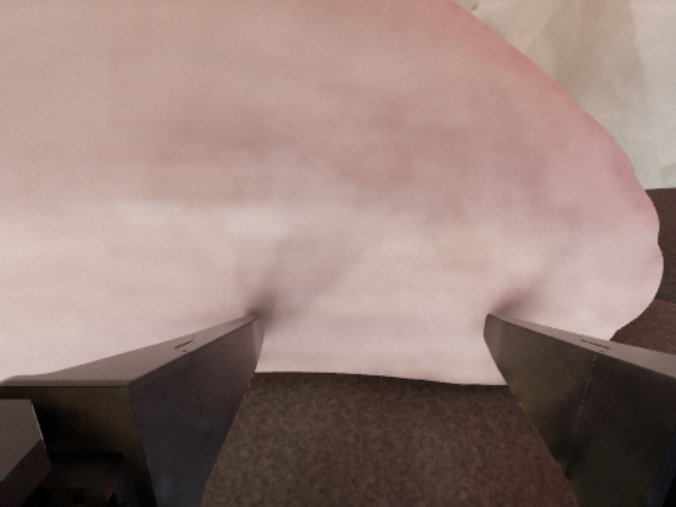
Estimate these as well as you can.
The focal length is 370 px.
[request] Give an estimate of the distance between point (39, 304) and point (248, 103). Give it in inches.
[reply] 3.6 inches.
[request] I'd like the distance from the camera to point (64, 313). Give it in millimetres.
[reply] 122 millimetres.
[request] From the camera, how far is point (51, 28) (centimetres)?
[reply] 11.7 centimetres.
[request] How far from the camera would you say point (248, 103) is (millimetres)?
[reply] 117 millimetres.
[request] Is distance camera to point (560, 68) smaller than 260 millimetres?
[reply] No.
